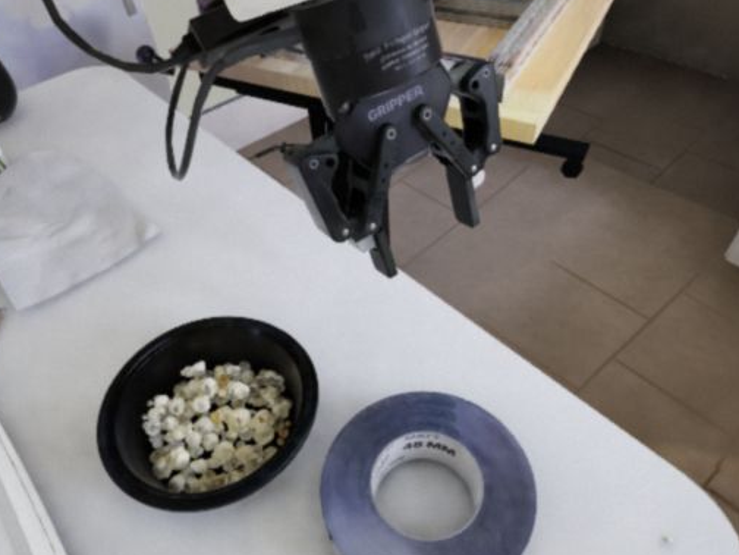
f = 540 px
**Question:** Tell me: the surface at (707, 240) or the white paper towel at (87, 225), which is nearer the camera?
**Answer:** The white paper towel at (87, 225).

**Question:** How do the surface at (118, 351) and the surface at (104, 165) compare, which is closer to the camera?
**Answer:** The surface at (118, 351).

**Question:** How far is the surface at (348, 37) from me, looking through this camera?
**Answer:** Approximately 10.7 inches.

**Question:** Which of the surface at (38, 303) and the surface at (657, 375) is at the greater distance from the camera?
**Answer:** The surface at (657, 375).

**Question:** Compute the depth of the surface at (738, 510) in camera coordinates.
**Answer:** Approximately 43.9 inches.

